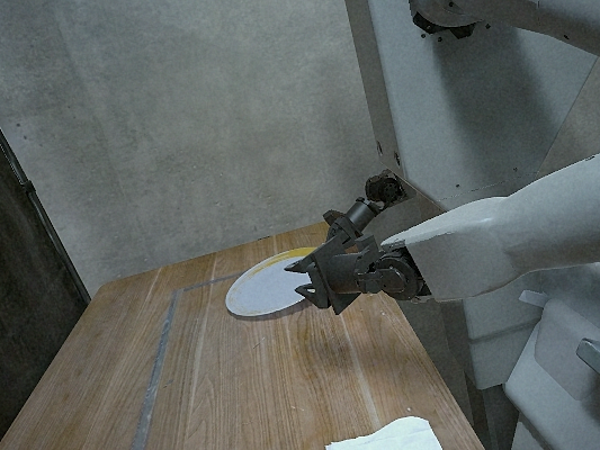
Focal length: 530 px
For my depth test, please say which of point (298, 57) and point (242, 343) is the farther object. point (298, 57)
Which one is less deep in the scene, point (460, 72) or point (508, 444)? point (460, 72)
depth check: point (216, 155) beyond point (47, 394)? yes
